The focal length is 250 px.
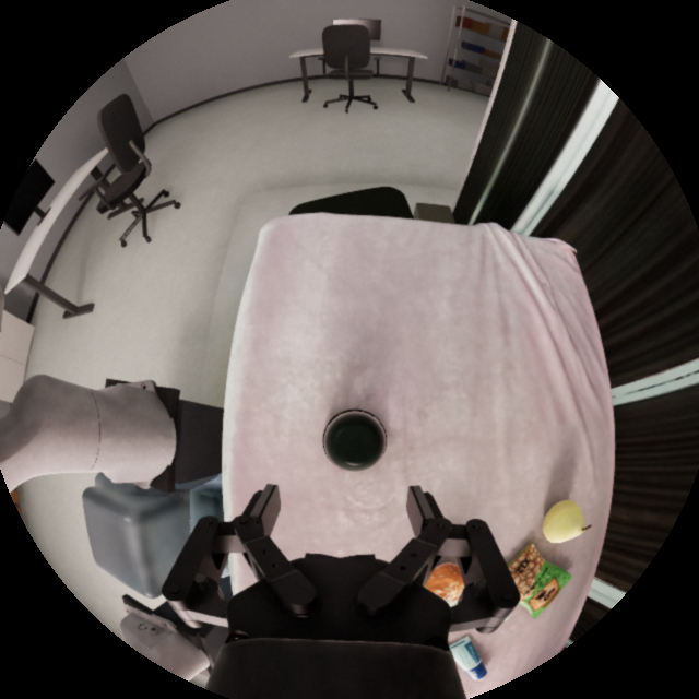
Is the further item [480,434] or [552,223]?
[552,223]

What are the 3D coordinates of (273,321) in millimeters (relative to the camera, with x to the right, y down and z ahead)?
(-117, -43, 377)

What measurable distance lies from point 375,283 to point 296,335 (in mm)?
148

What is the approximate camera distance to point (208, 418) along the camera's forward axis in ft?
1.361

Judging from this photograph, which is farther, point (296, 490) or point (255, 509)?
point (296, 490)

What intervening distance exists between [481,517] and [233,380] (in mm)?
422

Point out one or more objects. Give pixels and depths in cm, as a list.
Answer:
- yellow pear (565,519): 21.9 cm
- snack bag (525,567): 22.8 cm

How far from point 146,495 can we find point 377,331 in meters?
0.580

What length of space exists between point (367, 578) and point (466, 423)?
0.985ft

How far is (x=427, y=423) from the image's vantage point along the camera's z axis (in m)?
0.328

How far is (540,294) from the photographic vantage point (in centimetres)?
38.4

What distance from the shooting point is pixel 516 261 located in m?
0.410

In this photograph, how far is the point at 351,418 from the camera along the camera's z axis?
10.61 inches

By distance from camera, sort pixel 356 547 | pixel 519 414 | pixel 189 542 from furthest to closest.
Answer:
1. pixel 519 414
2. pixel 356 547
3. pixel 189 542

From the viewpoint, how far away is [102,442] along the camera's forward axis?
0.589 ft

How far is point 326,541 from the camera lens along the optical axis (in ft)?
0.917

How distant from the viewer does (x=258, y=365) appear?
0.357 metres

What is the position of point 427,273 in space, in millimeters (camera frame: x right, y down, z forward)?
(131, -127, 400)
